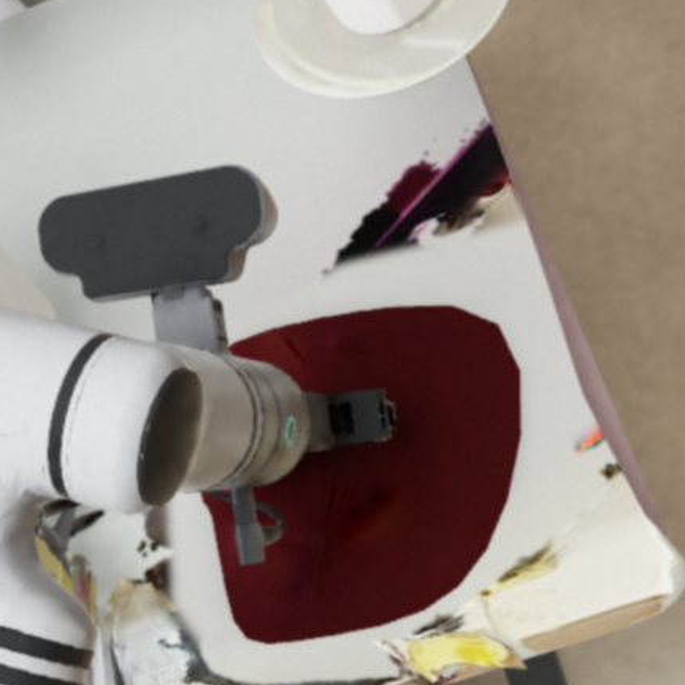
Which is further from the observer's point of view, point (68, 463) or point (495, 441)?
point (495, 441)

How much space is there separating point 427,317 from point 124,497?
41.4 centimetres

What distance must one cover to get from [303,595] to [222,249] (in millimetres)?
262

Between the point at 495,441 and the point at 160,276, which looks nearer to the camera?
the point at 160,276

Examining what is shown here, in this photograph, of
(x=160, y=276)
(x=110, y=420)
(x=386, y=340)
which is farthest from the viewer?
(x=386, y=340)

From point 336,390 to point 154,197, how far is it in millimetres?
253

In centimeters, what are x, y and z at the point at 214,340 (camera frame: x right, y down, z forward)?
(-5.2, -0.1, 62.4)

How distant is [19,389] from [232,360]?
14.6cm

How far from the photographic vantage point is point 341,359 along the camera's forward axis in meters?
0.869

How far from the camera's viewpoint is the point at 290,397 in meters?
0.657

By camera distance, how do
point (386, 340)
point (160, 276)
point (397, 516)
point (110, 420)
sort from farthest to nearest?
point (386, 340)
point (397, 516)
point (160, 276)
point (110, 420)

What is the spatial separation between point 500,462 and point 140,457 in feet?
1.248

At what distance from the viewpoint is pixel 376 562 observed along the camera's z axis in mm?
812

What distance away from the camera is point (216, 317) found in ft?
2.057

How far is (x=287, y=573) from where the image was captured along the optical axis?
2.693ft

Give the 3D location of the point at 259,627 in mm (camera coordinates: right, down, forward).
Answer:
(-45, 153, 823)

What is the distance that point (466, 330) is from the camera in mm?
866

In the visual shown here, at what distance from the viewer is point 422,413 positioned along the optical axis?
2.752 feet

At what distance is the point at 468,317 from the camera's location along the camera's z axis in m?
0.870

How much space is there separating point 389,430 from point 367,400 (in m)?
0.019

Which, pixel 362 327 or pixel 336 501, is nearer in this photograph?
pixel 336 501

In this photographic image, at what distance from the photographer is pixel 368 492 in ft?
2.690

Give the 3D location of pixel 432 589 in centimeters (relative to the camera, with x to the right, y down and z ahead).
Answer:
(4.7, 12.9, 80.5)
